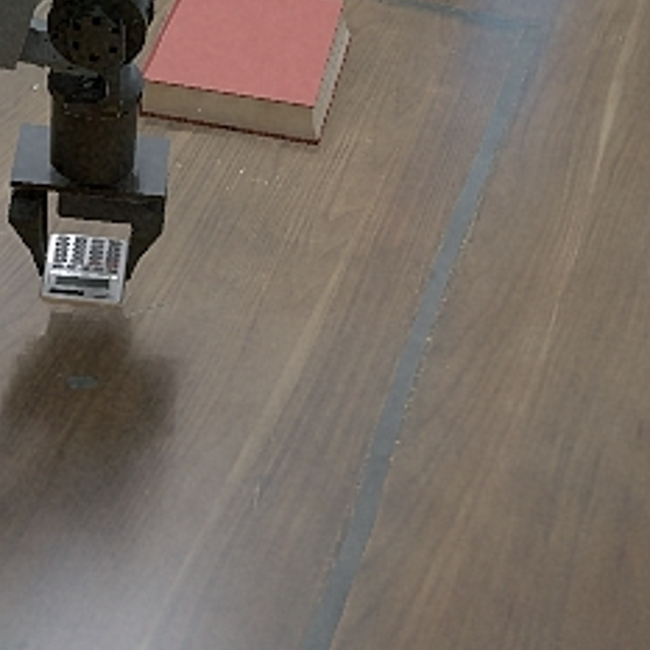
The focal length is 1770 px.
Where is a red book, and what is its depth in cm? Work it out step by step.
Position in the image: (241, 51)
Edges: (153, 43), (340, 74)
Size in the image = sqrt((340 - 153)^2 + (74 - 43)^2) = 190 px
Actual size: about 17.8 cm
Depth = focal length * actual size / size in the image = 1770 * 17.8 / 190 = 165.8 cm
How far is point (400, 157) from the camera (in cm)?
156.5
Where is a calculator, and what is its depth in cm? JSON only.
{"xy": [71, 283], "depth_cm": 123.9}
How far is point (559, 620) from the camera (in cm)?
109.3
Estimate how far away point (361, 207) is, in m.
1.483
